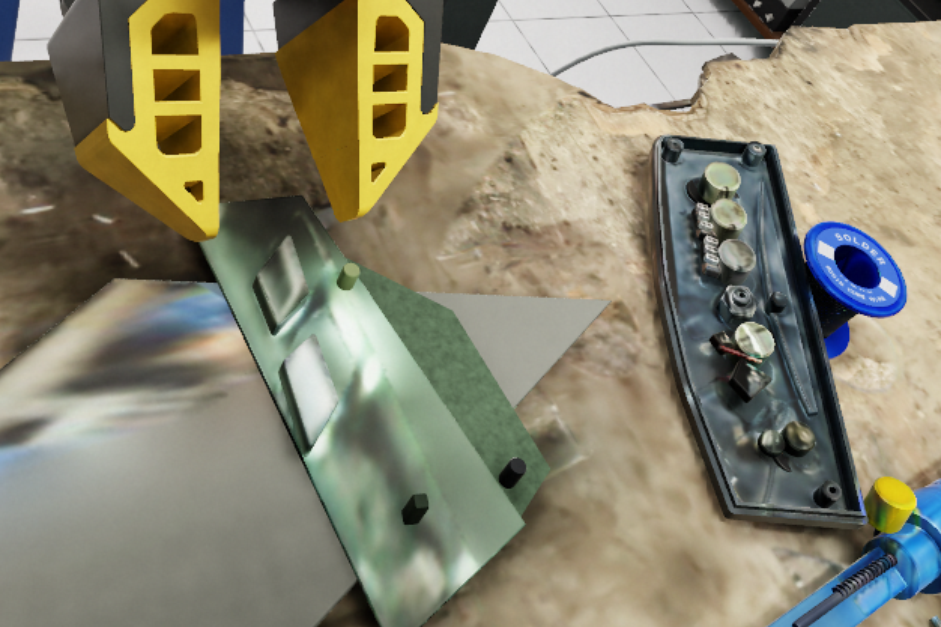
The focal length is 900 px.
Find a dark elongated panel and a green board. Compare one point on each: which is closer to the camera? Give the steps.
Dark elongated panel: at (728, 284), depth ≈ 37.0 cm
Green board: at (439, 474), depth ≈ 27.1 cm
Compare the depths: 27.1 < 37.0
Closer: green board
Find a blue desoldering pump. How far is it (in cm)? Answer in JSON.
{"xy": [910, 528], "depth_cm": 31.6}
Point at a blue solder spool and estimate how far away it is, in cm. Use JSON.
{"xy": [851, 268], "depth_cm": 38.9}
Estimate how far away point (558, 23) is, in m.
2.07
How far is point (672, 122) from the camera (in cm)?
45.7
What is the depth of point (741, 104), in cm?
49.5
